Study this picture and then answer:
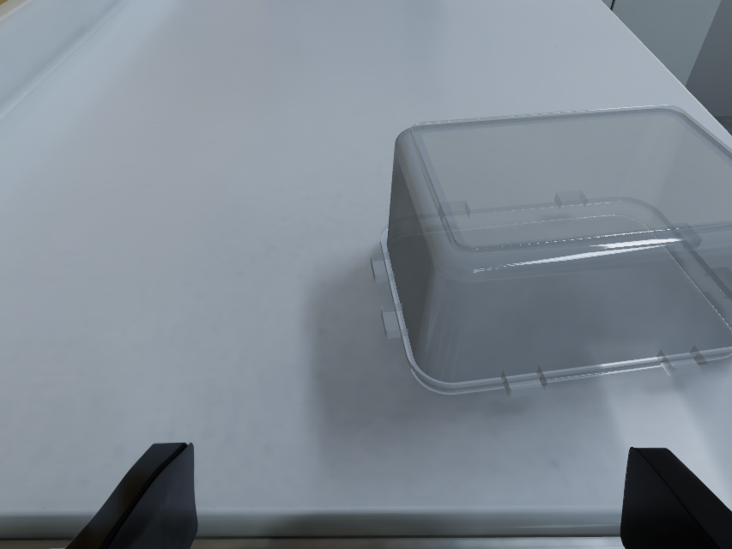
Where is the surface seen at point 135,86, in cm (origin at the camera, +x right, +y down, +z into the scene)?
(-21.3, -17.4, 48.7)

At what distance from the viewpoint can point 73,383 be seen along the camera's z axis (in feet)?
0.83

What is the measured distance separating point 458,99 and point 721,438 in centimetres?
33.8

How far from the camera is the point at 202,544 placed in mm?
203

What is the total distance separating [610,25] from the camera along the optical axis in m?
0.59

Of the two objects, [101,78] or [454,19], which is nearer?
[101,78]

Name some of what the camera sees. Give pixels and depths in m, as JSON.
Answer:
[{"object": "clear plastic container", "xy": [548, 250], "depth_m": 0.195}]

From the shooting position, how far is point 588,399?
0.24 metres

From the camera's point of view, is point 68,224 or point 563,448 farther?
point 68,224

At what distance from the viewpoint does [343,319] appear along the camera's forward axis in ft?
0.91

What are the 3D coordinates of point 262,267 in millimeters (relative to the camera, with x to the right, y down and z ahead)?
(-61, -4, 308)

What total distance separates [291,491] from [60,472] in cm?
9.7

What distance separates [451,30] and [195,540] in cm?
56.0

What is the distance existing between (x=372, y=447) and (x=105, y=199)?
25.8cm

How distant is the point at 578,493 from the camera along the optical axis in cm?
20.7

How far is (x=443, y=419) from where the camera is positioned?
0.764ft

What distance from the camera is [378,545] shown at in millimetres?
201

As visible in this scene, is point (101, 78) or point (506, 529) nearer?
point (506, 529)
